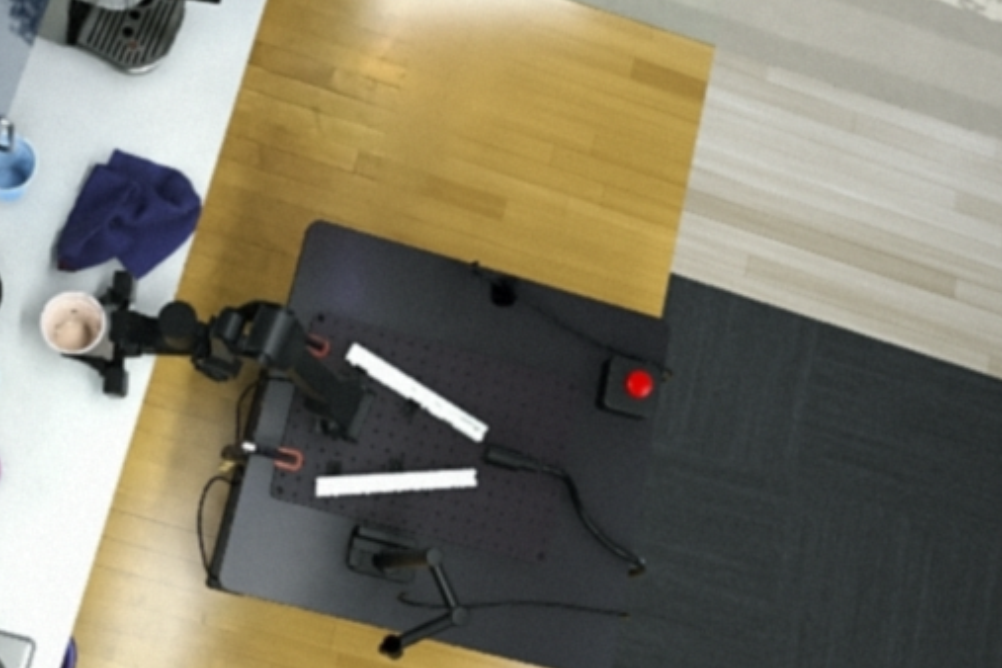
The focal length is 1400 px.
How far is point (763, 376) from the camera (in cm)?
333.6
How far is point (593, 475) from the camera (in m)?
2.287
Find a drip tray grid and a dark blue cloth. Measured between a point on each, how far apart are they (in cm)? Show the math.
Drip tray grid: at (143, 8), depth ≈ 224.4 cm
Dark blue cloth: at (141, 200), depth ≈ 217.7 cm
Gap across the image ≈ 31.0 cm
Depth gap = 224.4 - 217.7 = 6.7 cm
Straight-line distance = sqrt(gap across the image^2 + depth gap^2) = sqrt(31.0^2 + 6.7^2) = 31.7 cm
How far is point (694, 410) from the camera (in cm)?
327.5
